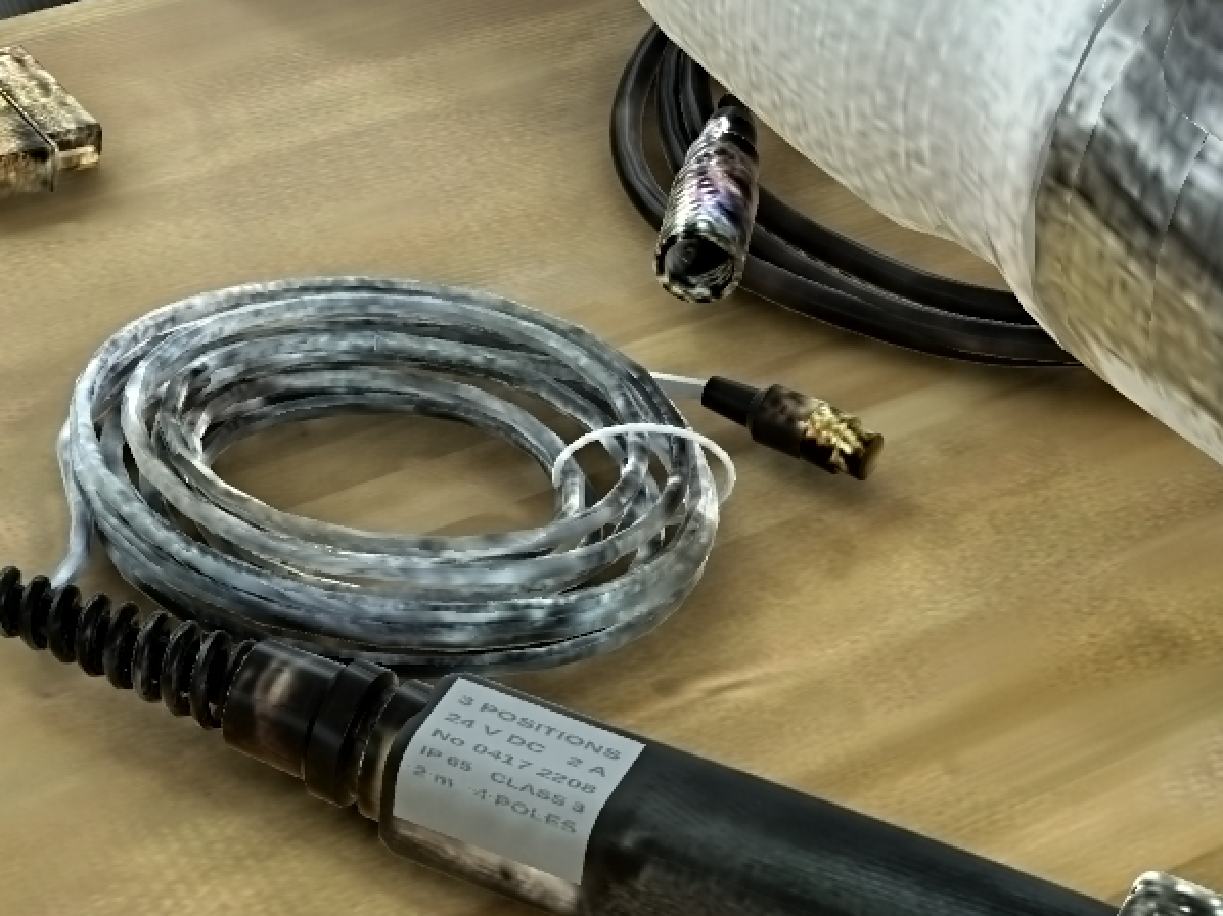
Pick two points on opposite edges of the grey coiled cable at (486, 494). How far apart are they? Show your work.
True span ≈ 14.6 cm
Opposite edges: (69, 409), (713, 540)
Apparent span = sqrt((713 - 69)^2 + (540 - 409)^2) = 657 px
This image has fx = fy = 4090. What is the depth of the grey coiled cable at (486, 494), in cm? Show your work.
Distance = focal length * true span / apparent span = 4090 * 14.6 / 657 = 90.9 cm
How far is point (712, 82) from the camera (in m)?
1.115
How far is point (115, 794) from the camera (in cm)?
84.1
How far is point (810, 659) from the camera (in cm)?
90.6
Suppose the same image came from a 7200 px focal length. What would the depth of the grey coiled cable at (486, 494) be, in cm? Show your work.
Distance = focal length * true span / apparent span = 7200 * 14.6 / 657 = 160.0 cm
